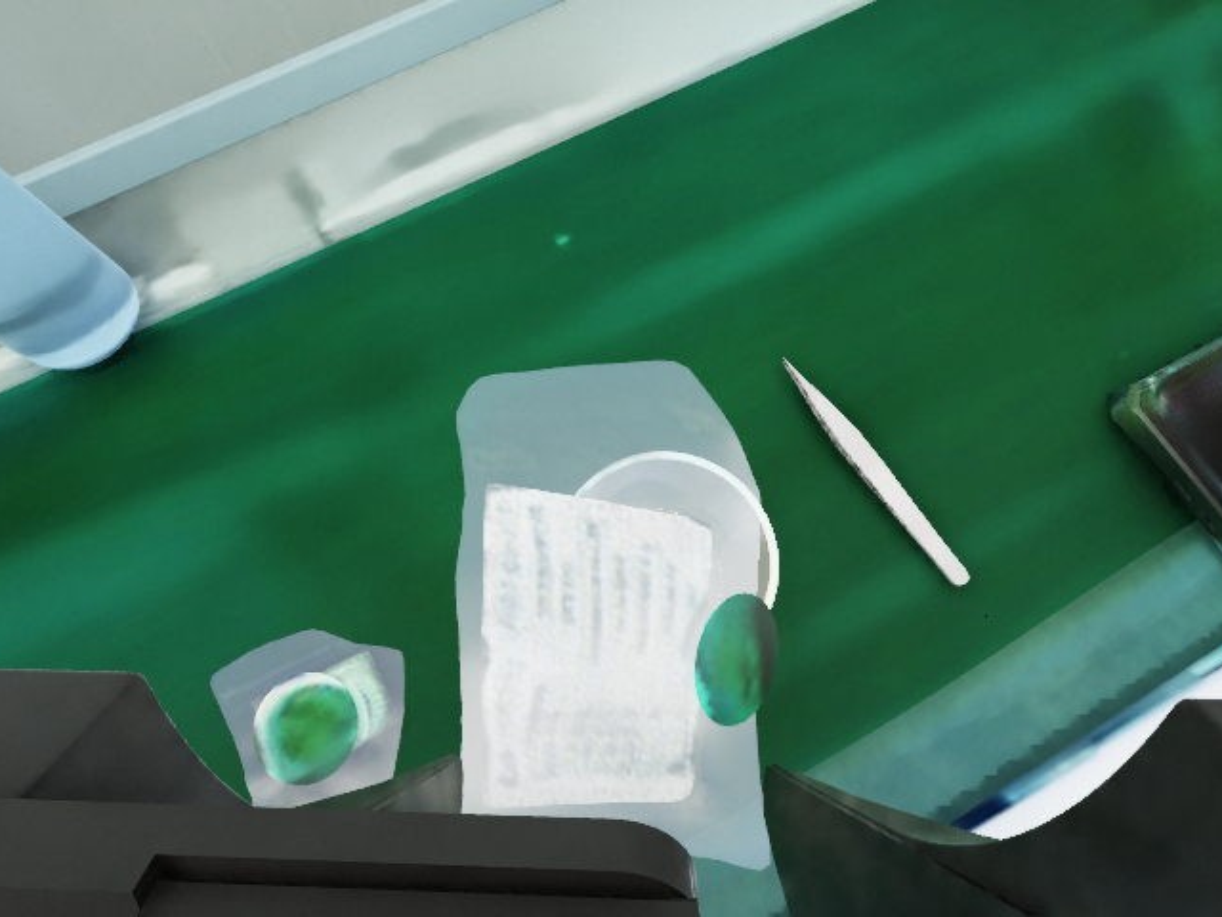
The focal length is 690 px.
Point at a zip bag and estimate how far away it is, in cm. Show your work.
Pixel: (590, 618)
Edges: (458, 616), (772, 616)
Size in pixels = 772 − 458 = 314 px
True size ≈ 7.3 cm
Depth = focal length × true size / size in pixels = 690 × 7.3 / 314 = 16.0 cm
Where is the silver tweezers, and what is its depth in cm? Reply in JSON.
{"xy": [883, 486], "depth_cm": 27.2}
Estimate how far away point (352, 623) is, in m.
0.270
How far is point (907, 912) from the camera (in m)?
0.085
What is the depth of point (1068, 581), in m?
0.265
